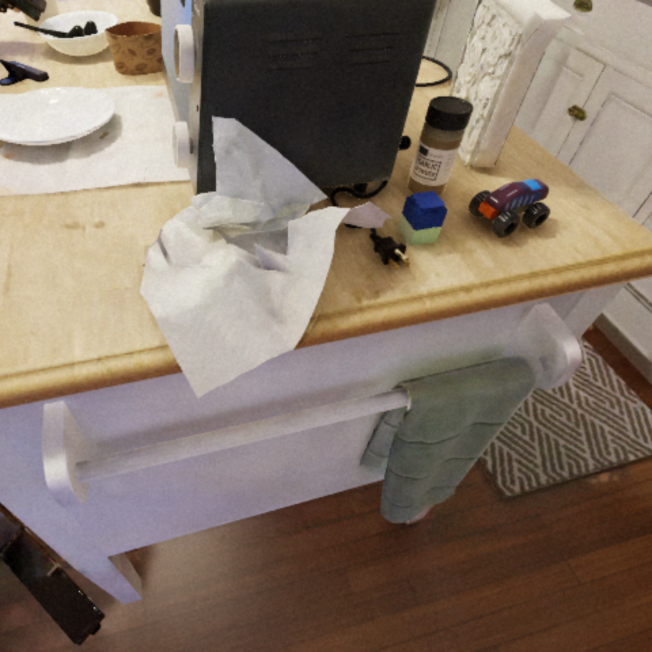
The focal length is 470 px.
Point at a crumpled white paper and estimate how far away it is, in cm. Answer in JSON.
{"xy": [251, 234], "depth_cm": 48.4}
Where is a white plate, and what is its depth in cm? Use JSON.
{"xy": [67, 107], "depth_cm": 67.6}
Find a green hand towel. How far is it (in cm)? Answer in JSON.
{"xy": [425, 463], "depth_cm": 59.1}
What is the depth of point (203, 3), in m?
0.376
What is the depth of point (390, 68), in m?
0.445
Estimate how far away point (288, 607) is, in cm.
105.4
